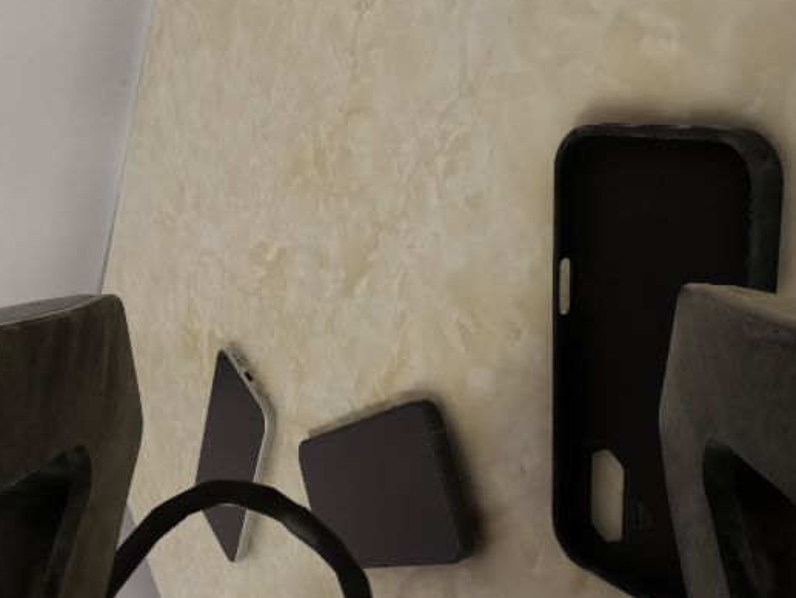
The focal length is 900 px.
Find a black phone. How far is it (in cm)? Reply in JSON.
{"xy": [361, 486], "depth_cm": 44.1}
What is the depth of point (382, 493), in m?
0.423
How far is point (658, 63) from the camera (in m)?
0.266
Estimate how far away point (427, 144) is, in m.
0.367
